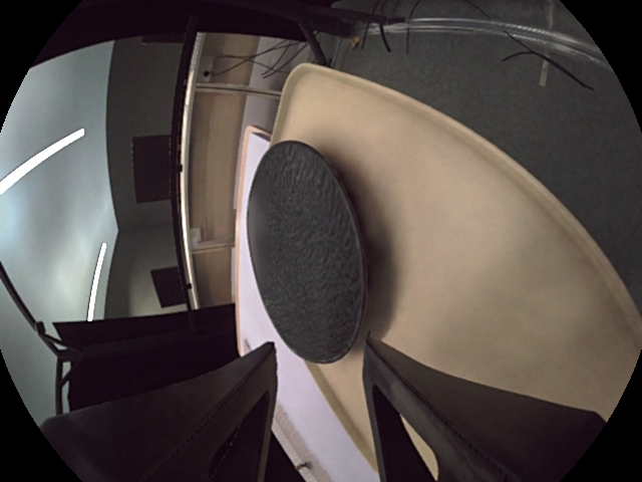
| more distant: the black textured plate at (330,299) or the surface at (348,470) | the surface at (348,470) |
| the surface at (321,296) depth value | 19.7cm |
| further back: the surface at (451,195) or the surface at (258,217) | the surface at (258,217) |
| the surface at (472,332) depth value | 9.8cm |
